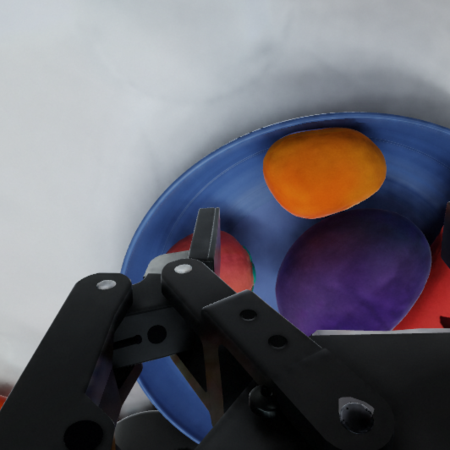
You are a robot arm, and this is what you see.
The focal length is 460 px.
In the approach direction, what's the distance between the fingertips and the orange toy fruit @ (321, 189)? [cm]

Roughly 4.5 cm.

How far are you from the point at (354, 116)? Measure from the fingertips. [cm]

The gap is 6.8 cm.

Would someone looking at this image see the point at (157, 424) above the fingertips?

No.

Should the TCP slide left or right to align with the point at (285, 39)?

Going by the photo, left.

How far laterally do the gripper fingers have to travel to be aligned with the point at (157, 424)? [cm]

8.8 cm to the left, more or less.

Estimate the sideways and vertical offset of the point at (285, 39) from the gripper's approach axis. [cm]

To line the gripper up with the point at (285, 39) in its own frame, it should move 1.0 cm to the left and 5.3 cm up.

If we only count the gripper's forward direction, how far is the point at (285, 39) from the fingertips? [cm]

I'd say 10.1 cm.

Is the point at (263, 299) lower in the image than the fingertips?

Yes.

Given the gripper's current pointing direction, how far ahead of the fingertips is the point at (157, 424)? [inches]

3.3 in or so.

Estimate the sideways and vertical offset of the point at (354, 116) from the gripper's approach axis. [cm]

It's 2.0 cm to the right and 2.2 cm up.

